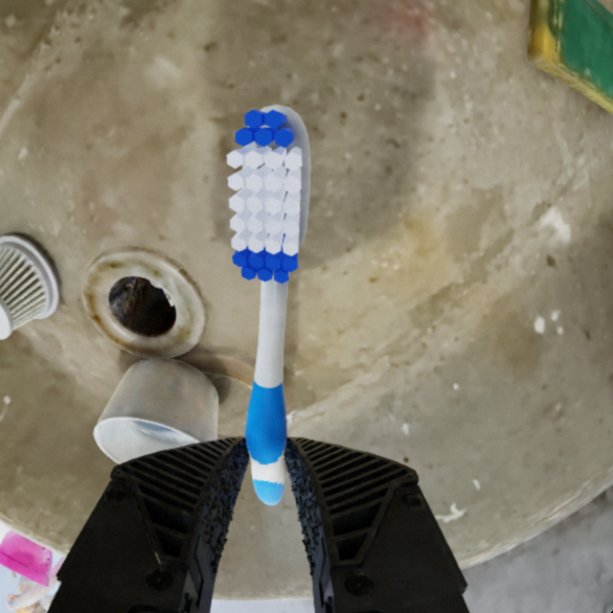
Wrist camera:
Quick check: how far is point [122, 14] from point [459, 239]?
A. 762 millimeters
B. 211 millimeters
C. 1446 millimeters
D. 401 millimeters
B. 211 millimeters

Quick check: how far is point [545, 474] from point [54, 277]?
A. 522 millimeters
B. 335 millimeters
B. 335 millimeters

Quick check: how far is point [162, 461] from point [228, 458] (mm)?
18 millimeters.

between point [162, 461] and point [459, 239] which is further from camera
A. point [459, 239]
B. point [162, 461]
A. point [459, 239]

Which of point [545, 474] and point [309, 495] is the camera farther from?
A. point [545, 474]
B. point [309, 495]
A. point [545, 474]

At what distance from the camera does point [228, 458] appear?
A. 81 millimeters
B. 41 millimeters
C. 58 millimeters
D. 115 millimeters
A. 81 millimeters

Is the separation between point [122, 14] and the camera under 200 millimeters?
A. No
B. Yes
B. Yes

